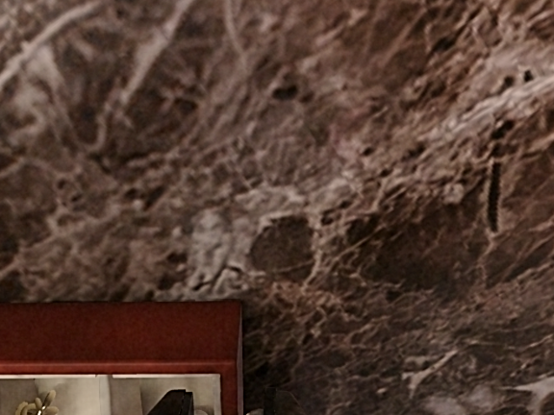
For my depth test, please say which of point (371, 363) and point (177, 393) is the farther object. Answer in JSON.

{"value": "point (371, 363)"}

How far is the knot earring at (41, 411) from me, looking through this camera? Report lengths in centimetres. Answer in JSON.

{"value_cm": 15.6}

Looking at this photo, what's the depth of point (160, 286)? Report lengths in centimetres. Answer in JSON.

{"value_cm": 16.5}

